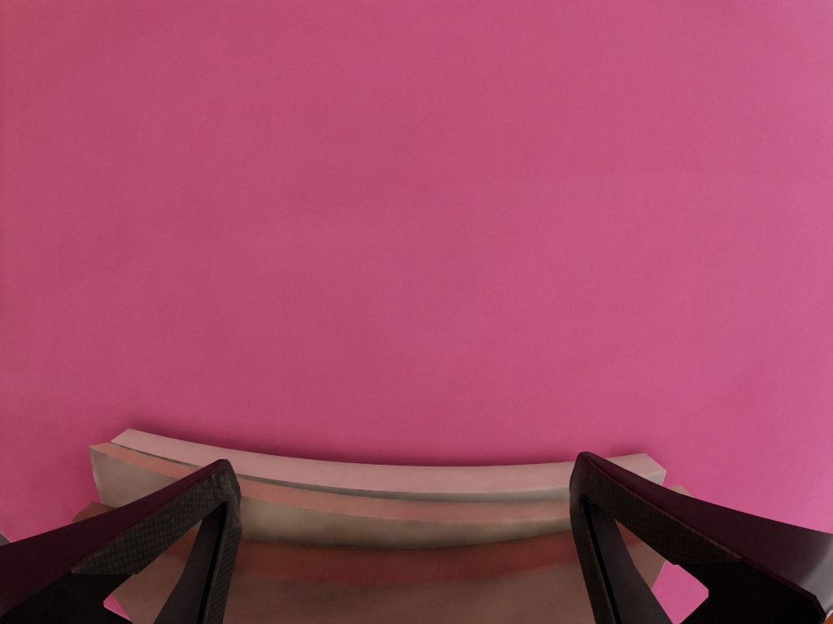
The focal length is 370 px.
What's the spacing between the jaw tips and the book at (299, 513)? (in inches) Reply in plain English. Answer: Measured at the fingertips, my distance to the book at (299, 513) is 1.6 inches.
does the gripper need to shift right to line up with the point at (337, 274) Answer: No
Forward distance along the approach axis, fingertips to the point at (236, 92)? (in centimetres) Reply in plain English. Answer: In the pointing direction, the distance still to close between the jaws and the point at (236, 92) is 6.9 centimetres.
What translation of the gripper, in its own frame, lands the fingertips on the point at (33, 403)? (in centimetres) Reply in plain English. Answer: In the end effector's own frame, reaching the point at (33, 403) takes a move of 22.0 centimetres to the left, 1.9 centimetres down and 4.1 centimetres forward.
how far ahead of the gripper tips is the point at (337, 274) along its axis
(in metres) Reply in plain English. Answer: The axial distance from the jaws to the point at (337, 274) is 0.055 metres.
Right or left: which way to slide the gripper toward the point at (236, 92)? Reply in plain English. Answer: From the hand's current position, the point at (236, 92) is to the left.
